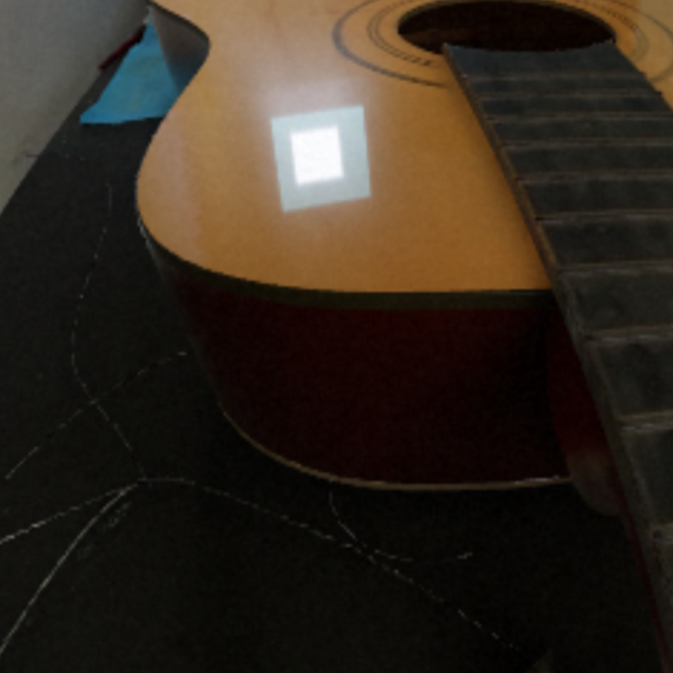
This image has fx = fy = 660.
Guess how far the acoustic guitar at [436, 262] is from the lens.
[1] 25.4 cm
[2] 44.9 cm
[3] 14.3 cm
[3] 14.3 cm
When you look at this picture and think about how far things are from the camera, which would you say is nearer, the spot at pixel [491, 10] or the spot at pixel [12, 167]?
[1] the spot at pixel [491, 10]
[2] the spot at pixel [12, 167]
[2] the spot at pixel [12, 167]
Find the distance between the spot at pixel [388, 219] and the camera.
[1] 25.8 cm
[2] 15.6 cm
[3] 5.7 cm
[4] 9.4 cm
[2] 15.6 cm
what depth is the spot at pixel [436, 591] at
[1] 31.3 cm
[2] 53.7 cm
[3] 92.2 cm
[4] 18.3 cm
[4] 18.3 cm
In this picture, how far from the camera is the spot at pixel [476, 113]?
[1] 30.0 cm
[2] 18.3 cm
[2] 18.3 cm
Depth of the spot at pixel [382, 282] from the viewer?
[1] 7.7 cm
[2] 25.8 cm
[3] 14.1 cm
[3] 14.1 cm
